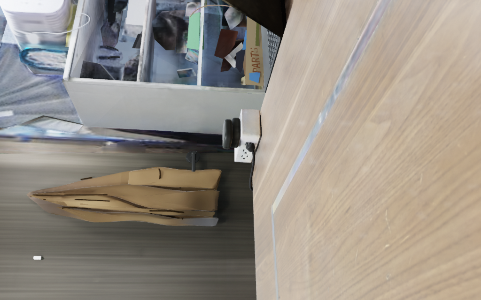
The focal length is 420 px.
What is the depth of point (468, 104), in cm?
25.0
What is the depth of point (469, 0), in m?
0.252
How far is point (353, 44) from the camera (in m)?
0.432
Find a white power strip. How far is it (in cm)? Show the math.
Position in the image: (250, 131)
Endpoints: (240, 134), (261, 138)
Size in pixels = √((261 − 240)² + (138 − 134)²) = 21 px
Physical size ≈ 4.9 cm
Depth = focal length × physical size ÷ size in pixels = 420 × 4.9 ÷ 21 = 98.0 cm
